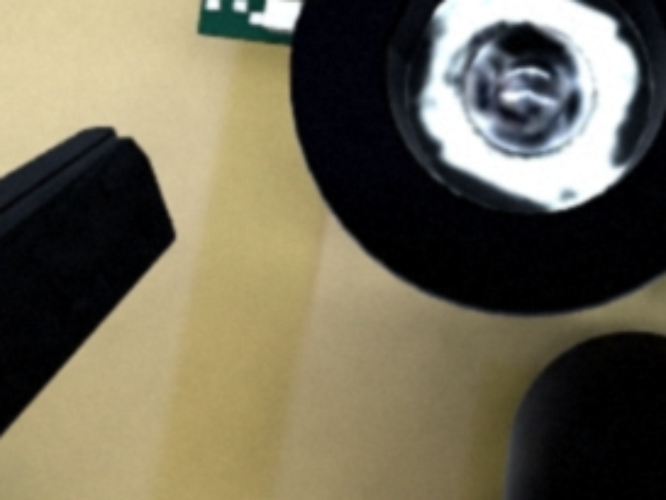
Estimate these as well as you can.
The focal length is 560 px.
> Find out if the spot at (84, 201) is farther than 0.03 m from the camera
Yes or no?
yes
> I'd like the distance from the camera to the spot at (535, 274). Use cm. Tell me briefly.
From the lens, the spot at (535, 274) is about 9.1 cm away.
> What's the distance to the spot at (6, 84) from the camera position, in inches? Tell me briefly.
Relative to the camera, the spot at (6, 84) sits at a depth of 10.1 in.
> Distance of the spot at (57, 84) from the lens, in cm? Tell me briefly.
From where the picture was taken, the spot at (57, 84) is about 25.1 cm away.
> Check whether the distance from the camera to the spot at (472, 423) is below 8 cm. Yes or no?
no
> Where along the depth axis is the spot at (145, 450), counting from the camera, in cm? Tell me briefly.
From the viewpoint of this photo, the spot at (145, 450) is 24.5 cm away.
